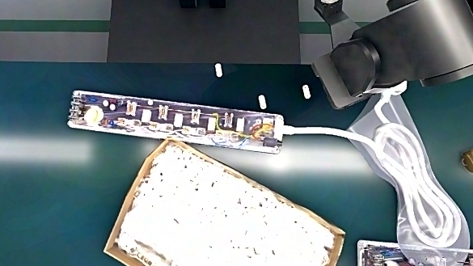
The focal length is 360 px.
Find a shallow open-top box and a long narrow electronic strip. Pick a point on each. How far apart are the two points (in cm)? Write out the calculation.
Shallow open-top box: pixel (120, 218), depth ≈ 52.6 cm
Long narrow electronic strip: pixel (239, 133), depth ≈ 54.9 cm
Gap in the image plane ≈ 21.5 cm
Depth gap = 54.9 − 52.6 = 2.3 cm
Straight-line distance = √(gap in the image plane² + depth gap²) = √(21.5² + 2.3²) = 21.6 cm
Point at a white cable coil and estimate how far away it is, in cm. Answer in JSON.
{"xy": [399, 158], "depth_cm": 52.8}
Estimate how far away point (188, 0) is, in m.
1.105
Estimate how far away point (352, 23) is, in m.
0.437
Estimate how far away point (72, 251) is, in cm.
55.2
